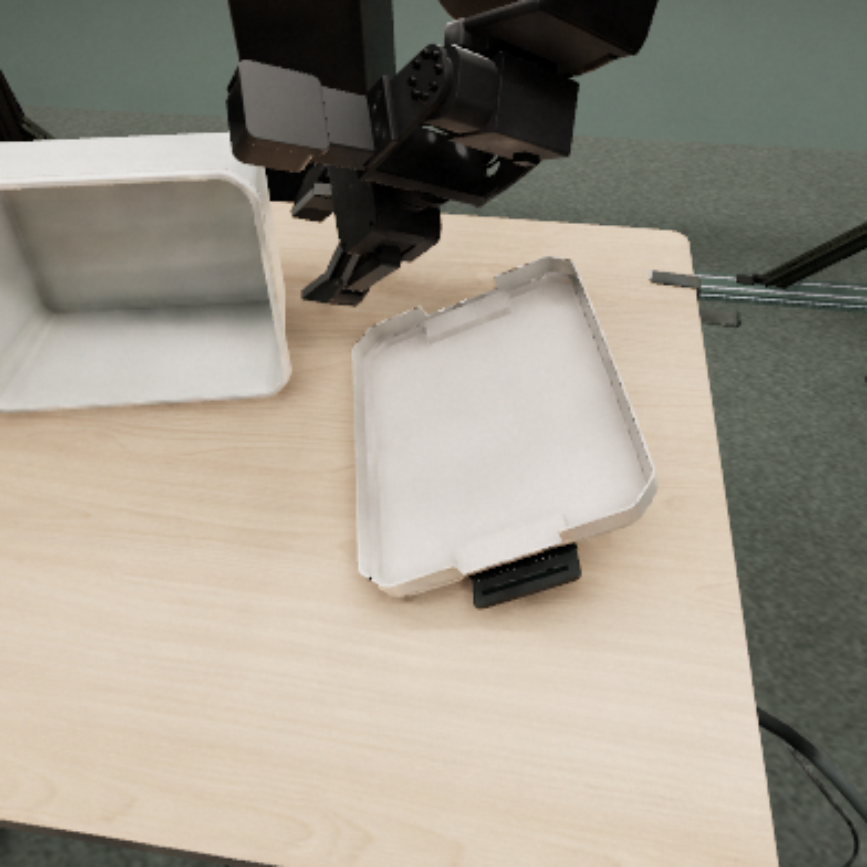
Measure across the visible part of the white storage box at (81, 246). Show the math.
Actual size ≈ 19.8 cm
Opposite edges: (75, 139), (92, 408)
Size in pixels = √((92 − 75)² + (408 − 139)²) = 270 px
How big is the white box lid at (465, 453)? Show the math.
Actual size ≈ 18.9 cm
Opposite edges: (356, 495), (626, 393)
Size in pixels = √((626 − 356)² + (495 − 393)²) = 289 px
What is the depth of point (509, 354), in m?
0.551
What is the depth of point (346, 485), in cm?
52.3
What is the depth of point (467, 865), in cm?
35.9
